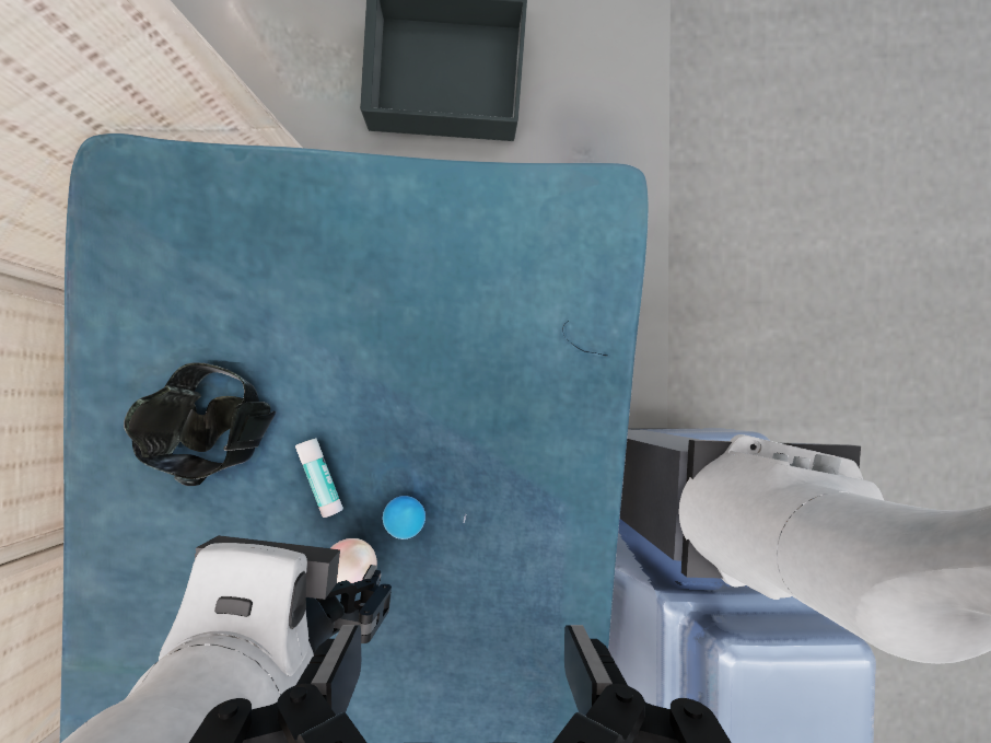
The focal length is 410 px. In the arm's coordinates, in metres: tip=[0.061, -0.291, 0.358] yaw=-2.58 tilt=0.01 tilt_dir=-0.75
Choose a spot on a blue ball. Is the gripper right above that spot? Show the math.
Blue ball: pixel (405, 514)
Going straight down, the gripper lands at: (466, 482)
Gap right in the picture ≈ -0.070 m
Gap up in the picture ≈ -0.029 m
Picture right, in the arm's axes = (cos(yaw), sin(yaw)) = (cos(-2.58), sin(-2.58)) = (-0.846, -0.533)
Picture up, in the arm's axes = (-sin(yaw), cos(yaw)) = (0.533, -0.846)
Move = gap right · picture right + gap up · picture up = -0.070 · (-0.846, -0.533) + (-0.029) · (0.533, -0.846) = (0.044, 0.062) m
Goal = tip + move = (0.061, -0.291) + (0.044, 0.062) = (0.105, -0.229) m
Distance to move = √(0.044² + 0.062²) = 0.076 m
Lined up (within 0.02 m)? 0.076 ≥ 0.02, so no
